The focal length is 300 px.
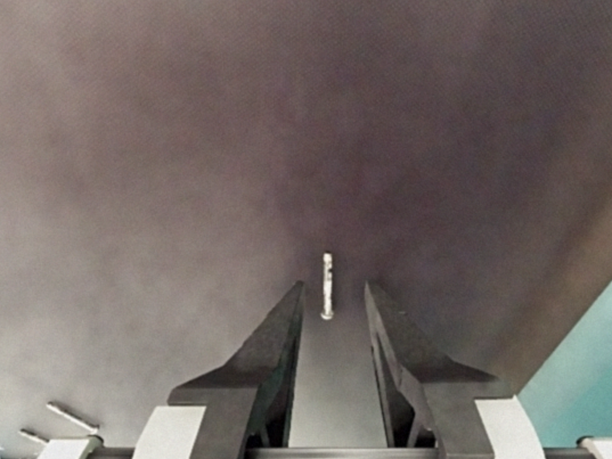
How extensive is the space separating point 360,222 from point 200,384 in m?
0.09

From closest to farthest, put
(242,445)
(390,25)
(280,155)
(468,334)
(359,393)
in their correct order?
(242,445)
(390,25)
(280,155)
(468,334)
(359,393)

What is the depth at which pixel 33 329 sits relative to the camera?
0.634ft

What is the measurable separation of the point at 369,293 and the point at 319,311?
4.2cm

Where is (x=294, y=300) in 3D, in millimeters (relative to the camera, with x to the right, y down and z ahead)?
(-4, 33, 136)

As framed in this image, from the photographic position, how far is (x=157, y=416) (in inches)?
3.07

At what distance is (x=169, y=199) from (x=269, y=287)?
0.07 metres

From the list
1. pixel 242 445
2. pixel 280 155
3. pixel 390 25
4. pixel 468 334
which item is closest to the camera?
pixel 242 445

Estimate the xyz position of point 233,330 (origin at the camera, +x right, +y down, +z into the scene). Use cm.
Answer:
(-4.3, 6.2, 18.4)

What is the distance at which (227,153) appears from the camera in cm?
12.8

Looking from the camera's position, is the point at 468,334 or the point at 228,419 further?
the point at 468,334

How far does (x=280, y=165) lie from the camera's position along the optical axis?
0.13 metres

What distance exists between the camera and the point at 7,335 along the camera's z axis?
0.20 metres

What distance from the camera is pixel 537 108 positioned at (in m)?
0.11

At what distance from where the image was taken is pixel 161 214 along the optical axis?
0.14 meters

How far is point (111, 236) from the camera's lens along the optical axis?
0.504 feet

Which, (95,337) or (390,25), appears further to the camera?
(95,337)

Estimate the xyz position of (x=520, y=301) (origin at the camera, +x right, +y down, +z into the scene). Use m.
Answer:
(0.122, 0.041, 0.159)

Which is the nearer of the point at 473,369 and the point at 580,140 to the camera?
the point at 473,369

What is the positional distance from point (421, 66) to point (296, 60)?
4.3 centimetres

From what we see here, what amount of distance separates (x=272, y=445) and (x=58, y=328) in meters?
0.16

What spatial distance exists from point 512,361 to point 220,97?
228 mm

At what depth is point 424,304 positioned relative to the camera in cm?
16.4
